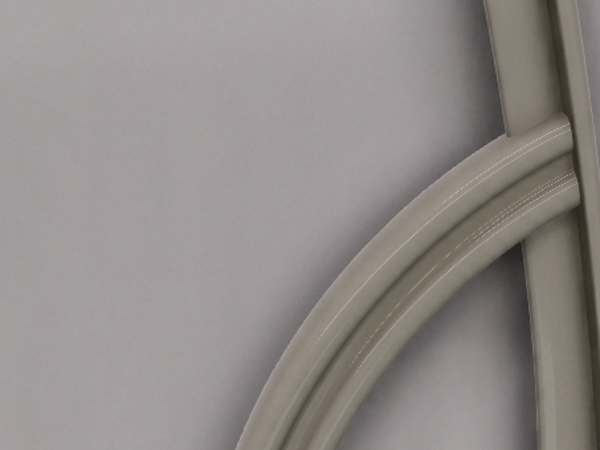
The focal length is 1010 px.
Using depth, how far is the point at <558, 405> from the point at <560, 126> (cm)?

3.2 cm

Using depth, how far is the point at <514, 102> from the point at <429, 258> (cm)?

1.8 cm

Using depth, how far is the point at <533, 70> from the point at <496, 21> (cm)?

0.6 cm

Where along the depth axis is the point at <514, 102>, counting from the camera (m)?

0.103 m

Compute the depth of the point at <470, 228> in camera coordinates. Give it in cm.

10.5 cm

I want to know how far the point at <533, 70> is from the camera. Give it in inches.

4.0 in

